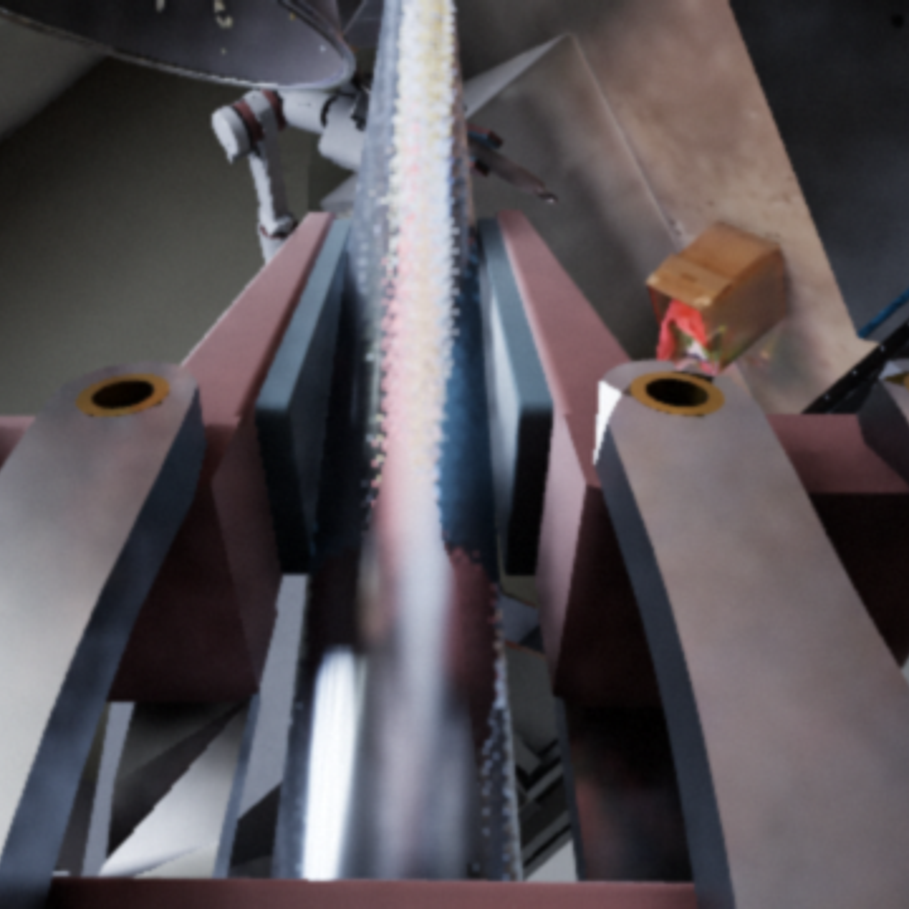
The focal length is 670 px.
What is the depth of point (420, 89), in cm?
11.0
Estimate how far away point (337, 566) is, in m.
0.059
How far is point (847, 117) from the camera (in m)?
0.748
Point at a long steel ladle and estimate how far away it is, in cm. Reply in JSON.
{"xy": [415, 753], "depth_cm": 4.8}
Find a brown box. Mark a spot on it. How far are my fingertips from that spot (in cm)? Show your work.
Where the fingertips would meet: at (416, 281), depth ≈ 10.8 cm
Brown box: at (713, 273), depth ≈ 162.2 cm
Forward = object depth - fingertip depth = 162.2 - 10.8 = 151.4 cm
Right of the fingertips ≈ 71.5 cm
Down from the fingertips ≈ -40.8 cm
Total distance = √(forward² + right² + down²) = √(151.4² + 71.5² + (-40.8)²) = 172.3 cm
